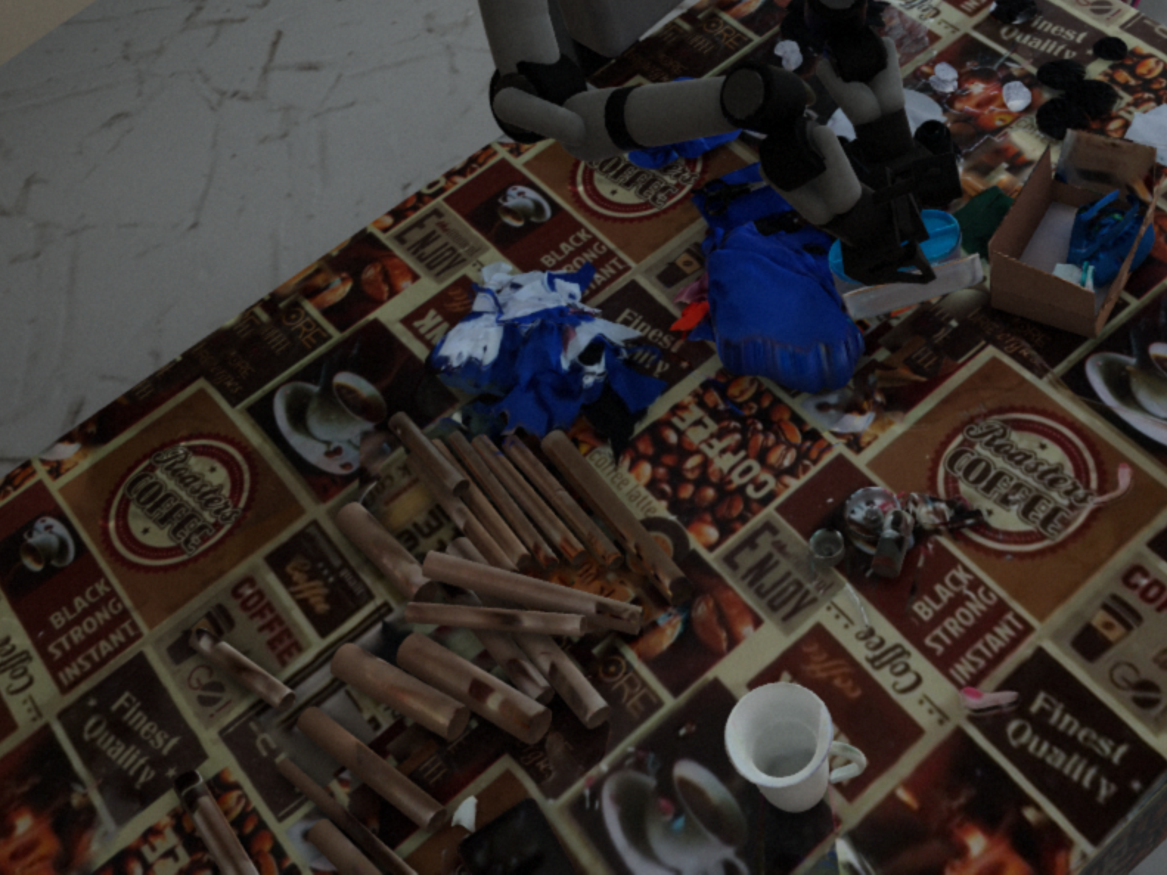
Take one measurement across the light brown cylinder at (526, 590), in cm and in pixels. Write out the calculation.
Actual size: about 22.5 cm
Opposite edges: (423, 562), (641, 622)
Size in pixels = sqrt((641 - 423)^2 + (622 - 562)^2) = 226 px
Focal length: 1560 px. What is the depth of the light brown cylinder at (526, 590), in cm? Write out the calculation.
Depth = focal length * actual size / size in pixels = 1560 * 22.5 / 226 = 155.3 cm
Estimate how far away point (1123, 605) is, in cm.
145.4
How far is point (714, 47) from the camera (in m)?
2.007
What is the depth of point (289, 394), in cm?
177.4
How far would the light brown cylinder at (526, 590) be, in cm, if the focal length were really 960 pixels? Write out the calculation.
Depth = focal length * actual size / size in pixels = 960 * 22.5 / 226 = 95.6 cm
